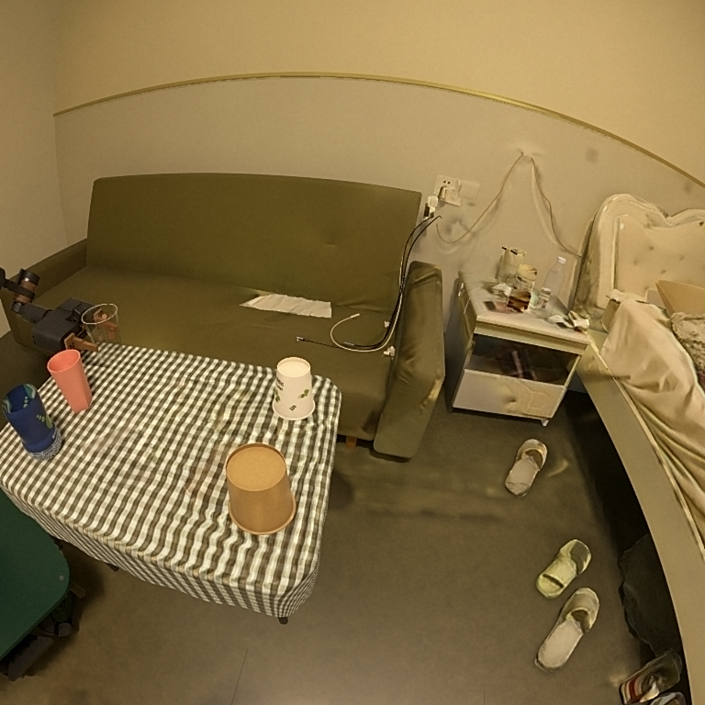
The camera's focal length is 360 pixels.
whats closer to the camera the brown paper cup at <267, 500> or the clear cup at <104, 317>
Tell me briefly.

The brown paper cup, it seems.

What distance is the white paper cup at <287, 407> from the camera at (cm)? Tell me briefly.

56.8 cm, roughly.

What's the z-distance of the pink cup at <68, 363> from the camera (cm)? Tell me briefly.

Close to 50.7 cm.

